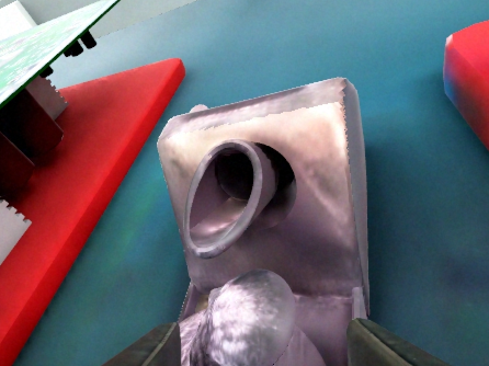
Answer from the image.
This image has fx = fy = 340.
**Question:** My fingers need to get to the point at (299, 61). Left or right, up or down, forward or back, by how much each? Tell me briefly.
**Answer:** Estimate: 0.042 m to the right, 0.087 m up and 0.213 m forward.

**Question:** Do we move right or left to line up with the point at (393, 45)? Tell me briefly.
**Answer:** Going by the photo, right.

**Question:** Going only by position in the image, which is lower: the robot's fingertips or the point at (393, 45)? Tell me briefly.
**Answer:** The robot's fingertips are lower in the image.

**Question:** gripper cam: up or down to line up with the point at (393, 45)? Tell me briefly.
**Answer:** Direction: up.

